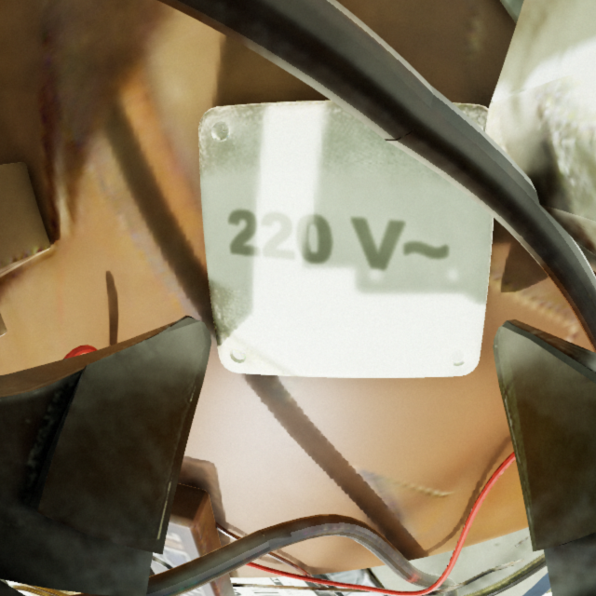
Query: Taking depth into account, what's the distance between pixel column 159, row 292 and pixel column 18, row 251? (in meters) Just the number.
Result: 0.06
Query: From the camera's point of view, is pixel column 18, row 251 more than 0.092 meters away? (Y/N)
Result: Y
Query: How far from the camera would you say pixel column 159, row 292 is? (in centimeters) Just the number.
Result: 14
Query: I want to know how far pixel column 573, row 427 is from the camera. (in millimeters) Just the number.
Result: 58
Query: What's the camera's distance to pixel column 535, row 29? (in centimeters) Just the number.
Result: 5
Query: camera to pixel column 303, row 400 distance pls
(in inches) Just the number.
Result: 6
